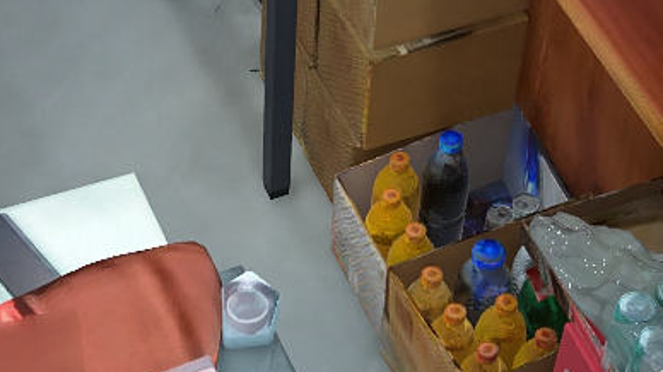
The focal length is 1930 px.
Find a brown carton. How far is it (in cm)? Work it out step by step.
Location: (416, 75)
Opposite edges: (317, 60), (515, 91)
Apparent span = √((515 - 317)² + (91 - 60)²) = 200 px
Real span ≈ 36.9 cm
Distance = focal length × real span / apparent span = 1930 × 36.9 / 200 = 356.1 cm
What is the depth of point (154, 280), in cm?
231.1
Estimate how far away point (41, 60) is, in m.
4.056
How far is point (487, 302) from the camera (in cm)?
335.6
